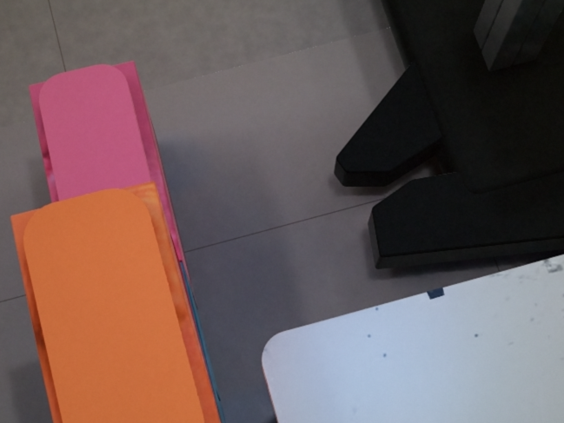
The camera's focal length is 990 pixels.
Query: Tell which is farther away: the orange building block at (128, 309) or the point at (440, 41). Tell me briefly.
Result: It's the point at (440, 41).
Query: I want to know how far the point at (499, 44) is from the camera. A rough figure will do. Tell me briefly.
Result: Looks like 1.5 metres.
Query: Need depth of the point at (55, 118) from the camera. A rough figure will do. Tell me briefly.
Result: It's roughly 1.3 metres from the lens.
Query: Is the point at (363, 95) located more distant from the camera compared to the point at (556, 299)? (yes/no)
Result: Yes.
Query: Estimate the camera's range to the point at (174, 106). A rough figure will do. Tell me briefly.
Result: It's about 1.7 metres away.
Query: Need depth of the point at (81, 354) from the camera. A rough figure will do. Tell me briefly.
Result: 0.9 metres from the camera.
